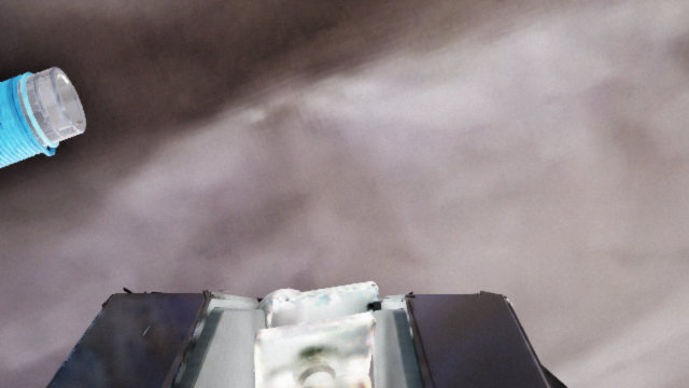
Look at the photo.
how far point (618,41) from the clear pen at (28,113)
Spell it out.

Eight centimetres.

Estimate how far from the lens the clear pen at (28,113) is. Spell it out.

Nine centimetres.

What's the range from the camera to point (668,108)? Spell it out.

Twelve centimetres.

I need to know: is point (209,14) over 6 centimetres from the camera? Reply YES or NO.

YES.

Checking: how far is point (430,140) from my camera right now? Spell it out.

Eleven centimetres.

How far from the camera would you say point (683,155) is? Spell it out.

Twelve centimetres.

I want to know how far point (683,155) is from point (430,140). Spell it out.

Four centimetres.

